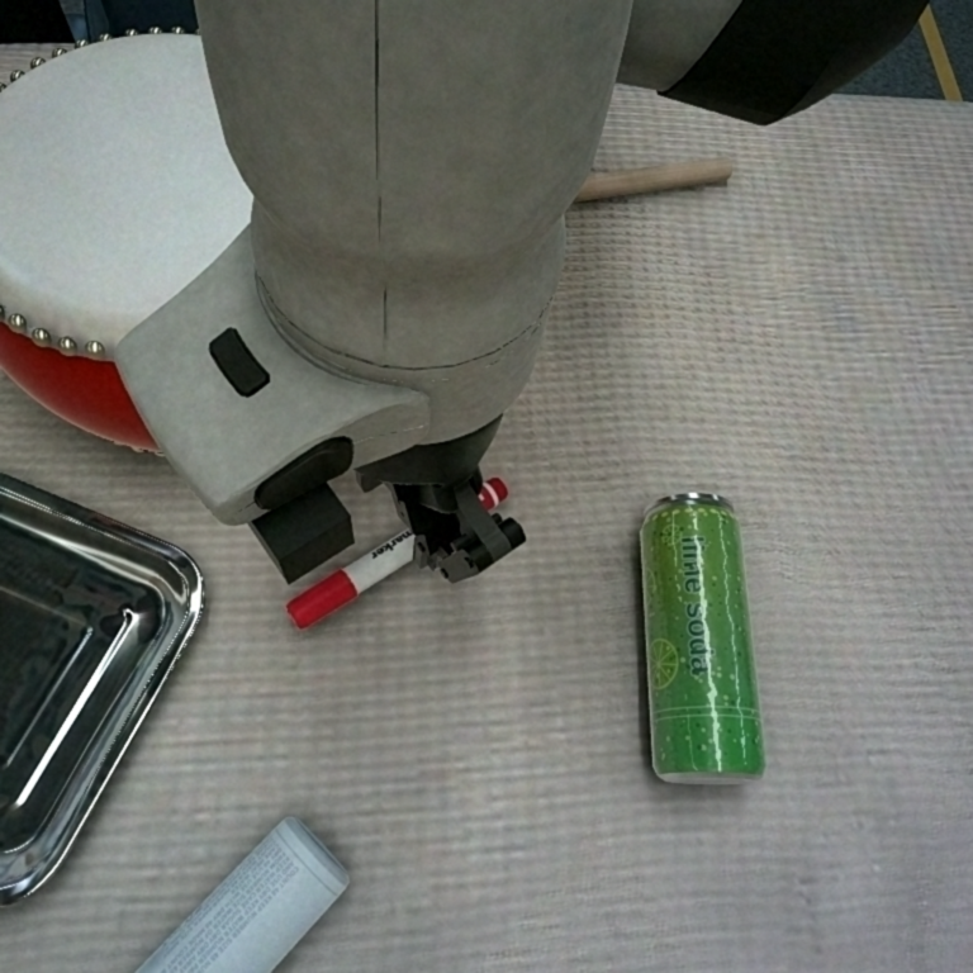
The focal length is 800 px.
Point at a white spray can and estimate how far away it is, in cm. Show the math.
Location: (226, 929)
Opposite edges: (213, 892), (282, 958)
Size in pixels = √((282 - 213)² + (958 - 892)²) = 95 px
Physical size ≈ 4.3 cm
Depth = focal length × physical size / size in pixels = 800 × 4.3 / 95 = 36.2 cm
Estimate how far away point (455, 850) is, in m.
0.409
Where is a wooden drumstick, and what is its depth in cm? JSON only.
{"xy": [722, 169], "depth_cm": 60.0}
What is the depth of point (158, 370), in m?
0.228
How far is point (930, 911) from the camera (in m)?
0.418
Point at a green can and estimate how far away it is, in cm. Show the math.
Location: (682, 601)
Opposite edges: (691, 492), (711, 783)
Size in pixels = √((711 - 691)² + (783 - 492)²) = 292 px
Physical size ≈ 15.1 cm
Depth = focal length × physical size / size in pixels = 800 × 15.1 / 292 = 41.4 cm
